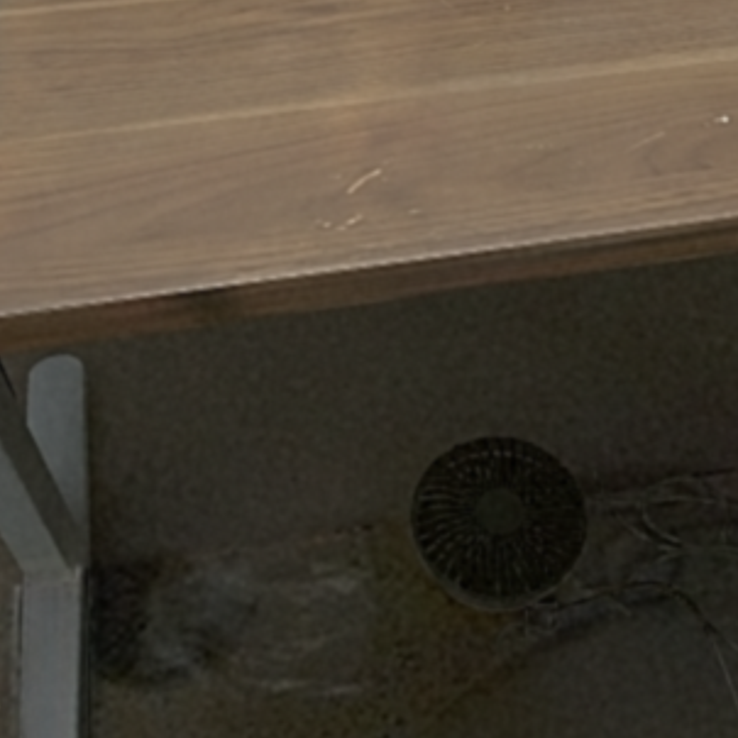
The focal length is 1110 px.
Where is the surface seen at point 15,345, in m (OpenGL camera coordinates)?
(-0.149, 0.011, -0.485)

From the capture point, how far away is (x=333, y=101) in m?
0.545

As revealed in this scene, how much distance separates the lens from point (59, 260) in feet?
1.599

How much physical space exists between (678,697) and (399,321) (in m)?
0.640

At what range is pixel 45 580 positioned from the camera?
4.334 feet

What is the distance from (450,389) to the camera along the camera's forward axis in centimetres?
151.8

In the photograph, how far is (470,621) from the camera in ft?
4.297

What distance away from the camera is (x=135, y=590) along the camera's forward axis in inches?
53.65

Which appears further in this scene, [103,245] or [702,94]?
[702,94]

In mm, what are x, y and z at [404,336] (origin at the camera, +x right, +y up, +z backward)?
(52, 48, -1580)

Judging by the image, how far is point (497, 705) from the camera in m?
1.248

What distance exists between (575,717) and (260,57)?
0.904m

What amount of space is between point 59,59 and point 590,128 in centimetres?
27.3

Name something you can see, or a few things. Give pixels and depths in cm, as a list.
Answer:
- floor fan (507, 555): 129.8 cm

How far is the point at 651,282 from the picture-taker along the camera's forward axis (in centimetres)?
161.8

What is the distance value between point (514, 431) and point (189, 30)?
965 mm
